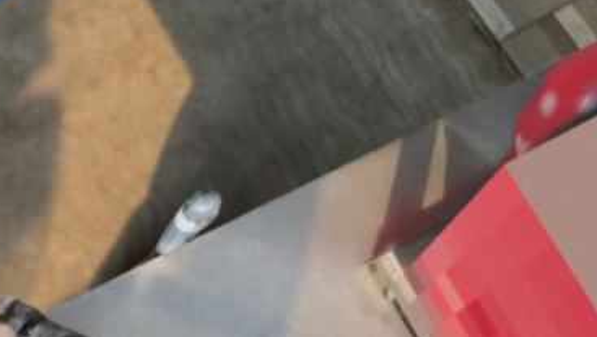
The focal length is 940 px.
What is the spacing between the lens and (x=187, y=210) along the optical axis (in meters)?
0.734

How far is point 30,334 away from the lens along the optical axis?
2.812ft

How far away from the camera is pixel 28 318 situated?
2.842ft

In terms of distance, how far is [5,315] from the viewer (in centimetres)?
87.5

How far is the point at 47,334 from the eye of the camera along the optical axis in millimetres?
847

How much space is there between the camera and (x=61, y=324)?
0.872 metres

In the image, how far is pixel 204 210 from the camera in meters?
0.738
